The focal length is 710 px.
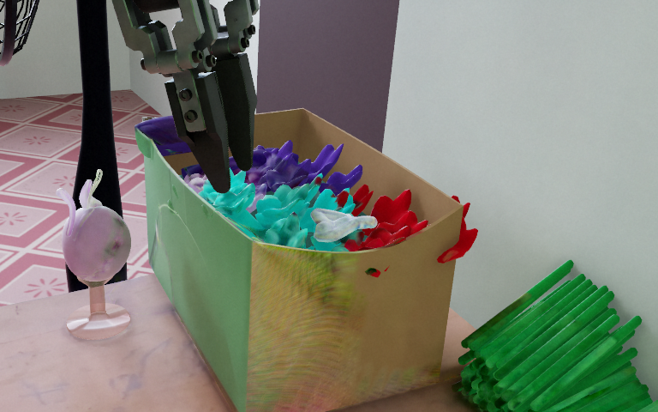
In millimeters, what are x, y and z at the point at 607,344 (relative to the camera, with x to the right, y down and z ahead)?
(192, 96, 488)

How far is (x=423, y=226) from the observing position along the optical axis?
502mm

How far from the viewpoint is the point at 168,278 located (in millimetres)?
603

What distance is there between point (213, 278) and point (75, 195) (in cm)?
40.4

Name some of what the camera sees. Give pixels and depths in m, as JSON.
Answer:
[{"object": "purple flower", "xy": [284, 151], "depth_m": 0.575}, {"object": "round stand", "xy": [91, 321], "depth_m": 0.567}, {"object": "teal flower", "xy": [230, 203], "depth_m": 0.474}]

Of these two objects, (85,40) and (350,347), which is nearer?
(350,347)

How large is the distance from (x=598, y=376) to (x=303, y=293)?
0.218 m

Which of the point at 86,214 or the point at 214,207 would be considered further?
the point at 86,214

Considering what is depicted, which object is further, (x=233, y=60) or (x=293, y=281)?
(x=293, y=281)

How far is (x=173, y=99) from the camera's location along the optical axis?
32.5cm

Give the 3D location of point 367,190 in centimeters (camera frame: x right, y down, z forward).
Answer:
(3.1, -1.2, 57.7)

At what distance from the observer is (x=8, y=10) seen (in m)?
0.581

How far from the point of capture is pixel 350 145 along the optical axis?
62.7 cm

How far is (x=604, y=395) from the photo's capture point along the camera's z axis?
19.21 inches

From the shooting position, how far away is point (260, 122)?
67.1cm

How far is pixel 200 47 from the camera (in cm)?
31.5

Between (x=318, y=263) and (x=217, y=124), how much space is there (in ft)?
0.461

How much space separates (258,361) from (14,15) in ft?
1.190
